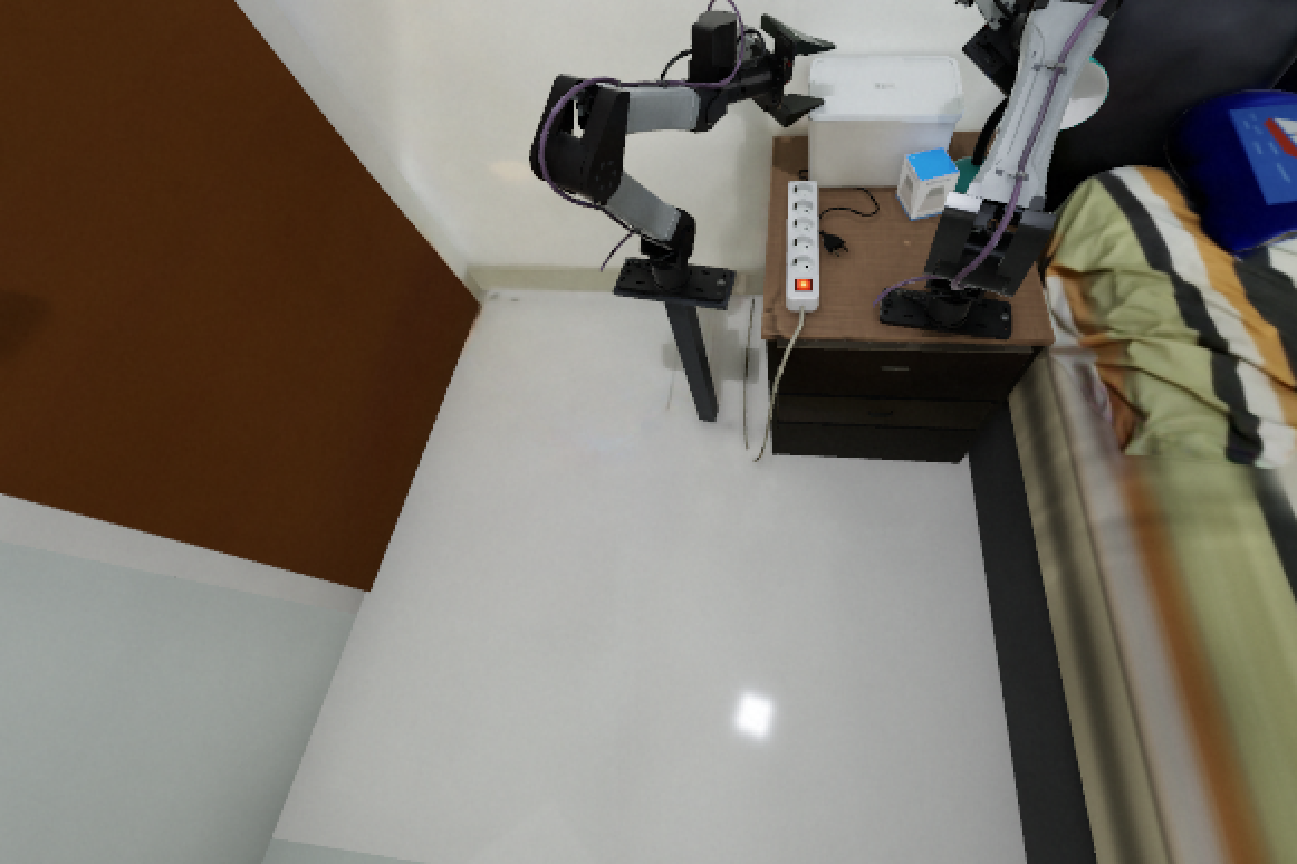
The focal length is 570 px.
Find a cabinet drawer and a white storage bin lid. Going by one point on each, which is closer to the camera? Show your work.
Cabinet drawer: at (932, 420), depth ≈ 115.7 cm
White storage bin lid: at (920, 88), depth ≈ 97.0 cm
Depths: 97.0 < 115.7
Closer: white storage bin lid
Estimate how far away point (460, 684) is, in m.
1.212
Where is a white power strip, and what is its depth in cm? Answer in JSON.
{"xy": [802, 231], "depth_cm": 101.9}
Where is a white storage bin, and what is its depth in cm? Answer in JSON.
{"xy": [871, 155], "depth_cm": 101.5}
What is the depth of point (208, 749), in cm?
98.1
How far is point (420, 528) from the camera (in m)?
1.405
